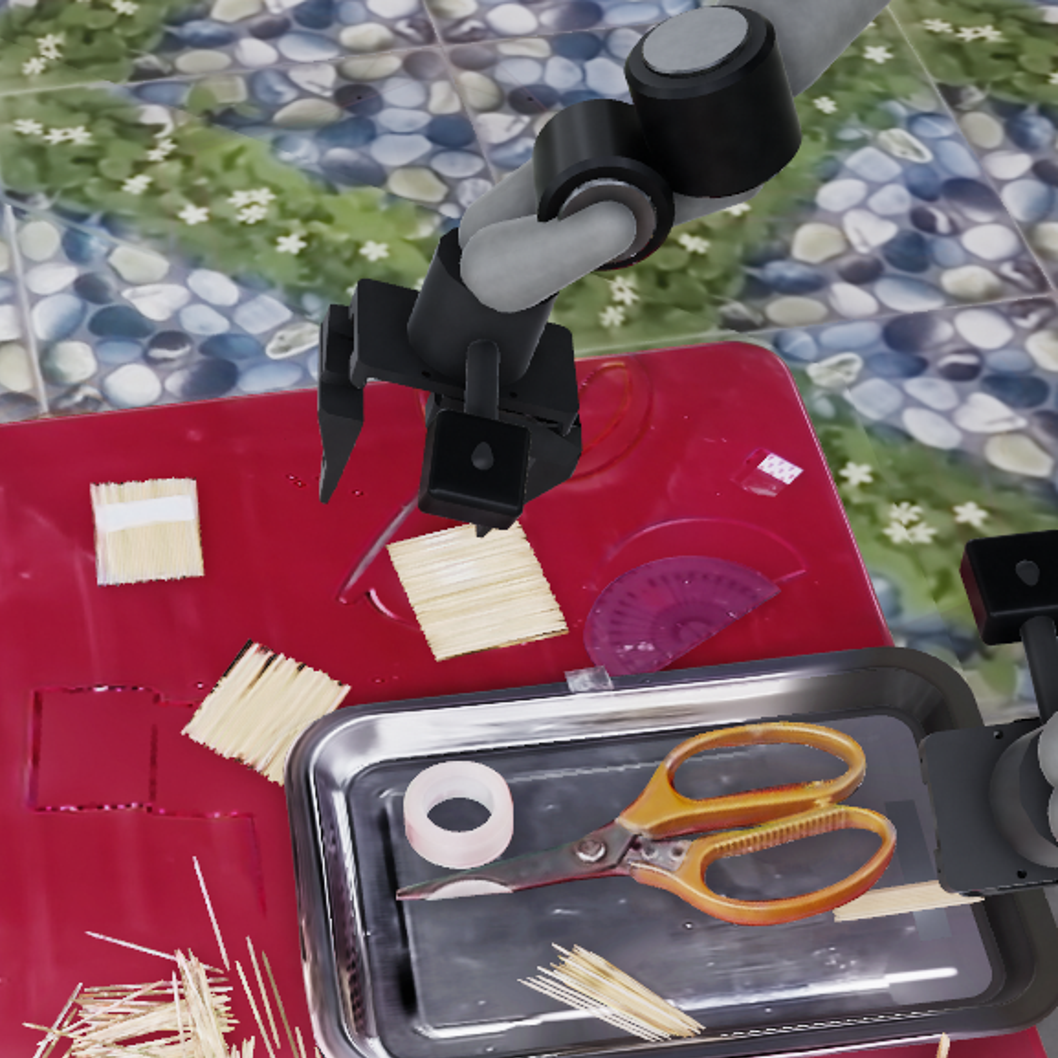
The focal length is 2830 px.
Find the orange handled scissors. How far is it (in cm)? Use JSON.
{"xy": [787, 811], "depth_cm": 124.2}
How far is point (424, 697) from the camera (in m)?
1.293
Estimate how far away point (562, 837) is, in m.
1.256
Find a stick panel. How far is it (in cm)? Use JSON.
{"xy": [151, 517], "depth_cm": 139.5}
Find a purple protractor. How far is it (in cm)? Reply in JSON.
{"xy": [624, 628], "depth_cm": 134.2}
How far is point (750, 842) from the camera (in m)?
1.236
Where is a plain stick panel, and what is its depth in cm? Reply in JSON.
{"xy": [263, 728], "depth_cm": 130.2}
